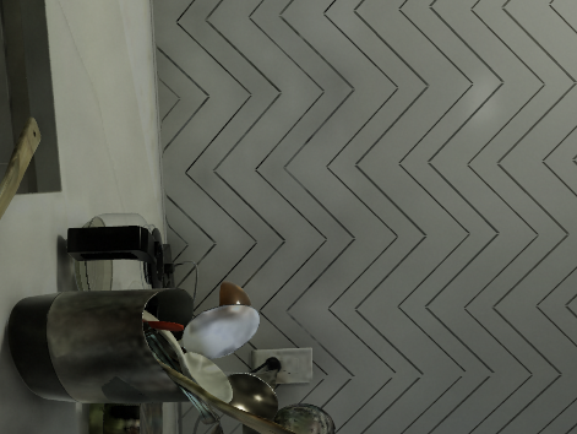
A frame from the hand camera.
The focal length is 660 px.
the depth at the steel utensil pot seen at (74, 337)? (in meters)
0.574 meters.
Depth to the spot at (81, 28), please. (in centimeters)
89.5 centimeters.
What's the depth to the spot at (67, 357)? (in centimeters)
58.0 centimeters.
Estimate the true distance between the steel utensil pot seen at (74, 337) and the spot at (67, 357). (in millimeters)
22 millimeters.
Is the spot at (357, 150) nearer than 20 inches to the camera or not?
No.
